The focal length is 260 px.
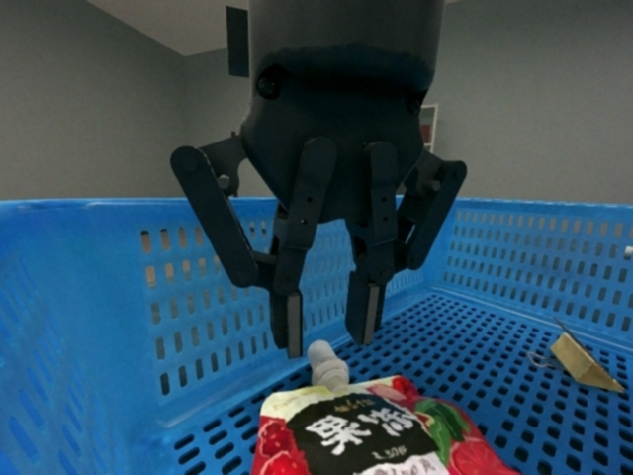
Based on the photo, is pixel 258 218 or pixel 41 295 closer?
pixel 41 295

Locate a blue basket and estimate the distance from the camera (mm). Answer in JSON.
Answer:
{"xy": [83, 278], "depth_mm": 98}

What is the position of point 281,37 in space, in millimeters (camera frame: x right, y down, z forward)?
(-11, -62, 79)

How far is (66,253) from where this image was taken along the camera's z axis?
0.309 ft

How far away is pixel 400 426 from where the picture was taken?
97mm

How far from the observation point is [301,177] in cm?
9.7

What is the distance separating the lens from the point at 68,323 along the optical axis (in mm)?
87

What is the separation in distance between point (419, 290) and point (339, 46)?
24.7 centimetres

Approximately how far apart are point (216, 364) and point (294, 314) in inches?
3.11

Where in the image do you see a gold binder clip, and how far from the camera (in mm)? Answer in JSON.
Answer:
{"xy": [587, 367], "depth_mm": 145}

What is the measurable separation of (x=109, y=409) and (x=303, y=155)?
0.391 feet

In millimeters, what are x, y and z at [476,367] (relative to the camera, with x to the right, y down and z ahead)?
(103, 84, 165)

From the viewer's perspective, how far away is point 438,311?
23.0 centimetres

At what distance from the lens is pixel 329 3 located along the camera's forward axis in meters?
0.072

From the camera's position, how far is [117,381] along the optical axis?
0.337ft

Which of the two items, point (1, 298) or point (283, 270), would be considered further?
point (283, 270)

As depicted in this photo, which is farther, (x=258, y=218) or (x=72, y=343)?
(x=258, y=218)

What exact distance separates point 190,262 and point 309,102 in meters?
0.093

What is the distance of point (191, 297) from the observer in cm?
25.4
